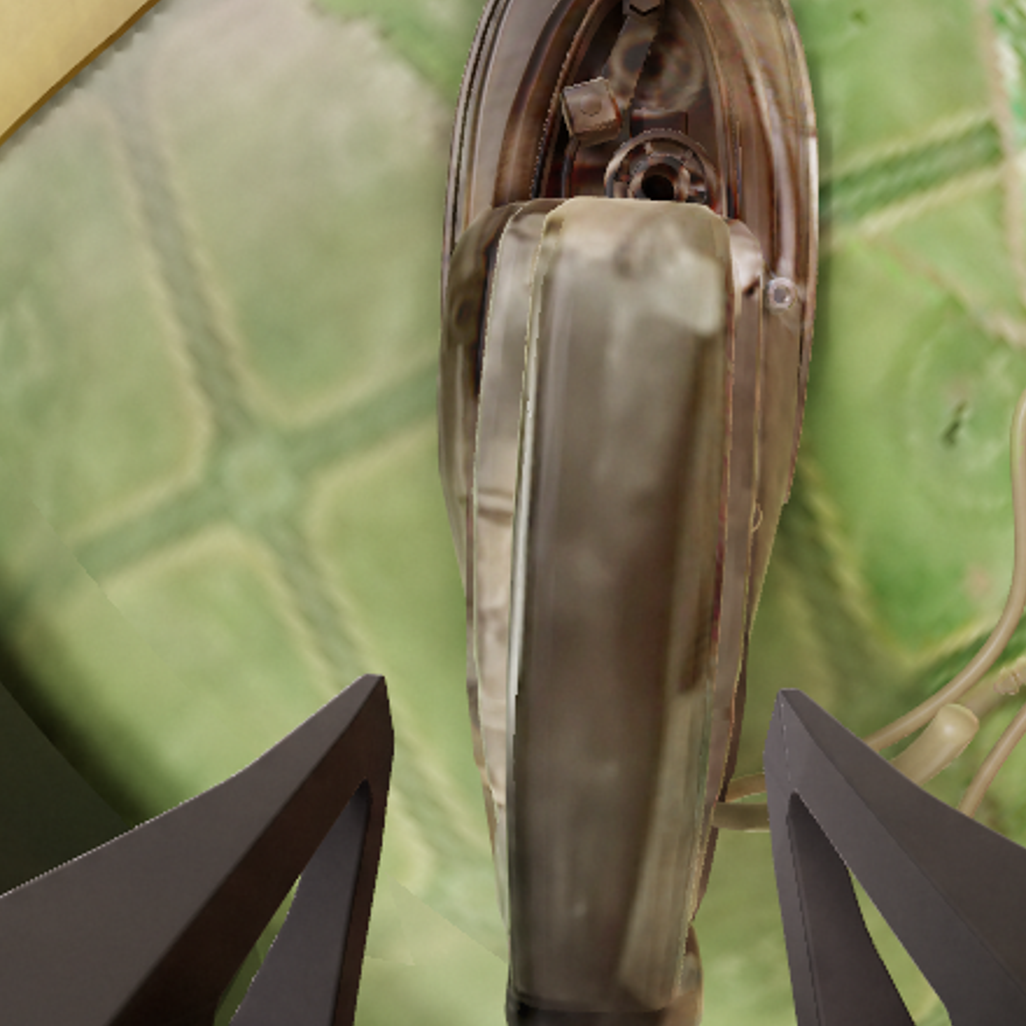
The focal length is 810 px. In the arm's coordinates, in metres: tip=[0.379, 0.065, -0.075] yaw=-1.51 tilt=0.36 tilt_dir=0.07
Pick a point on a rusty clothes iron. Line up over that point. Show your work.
Rusty clothes iron: at (598, 418)
Going straight down, the gripper lands at: (580, 673)
Gap right in the picture ≈ 0.001 m
Gap up in the picture ≈ 0.042 m
Picture right, in the arm's axes = (cos(yaw), sin(yaw)) = (cos(-1.51), sin(-1.51)) = (0.061, -0.998)
Picture up, in the arm's axes = (-sin(yaw), cos(yaw)) = (0.998, 0.061)
Move = gap right × picture right + gap up × picture up = 0.001 × (0.061, -0.998) + 0.042 × (0.998, 0.061) = (0.042, 0.002) m
Goal = tip + move = (0.379, 0.065) + (0.042, 0.002) = (0.421, 0.067) m
Distance to move = √(0.042² + 0.002²) = 0.042 m
Already lined up (within 0.02 m)? 0.042 ≥ 0.02, so no
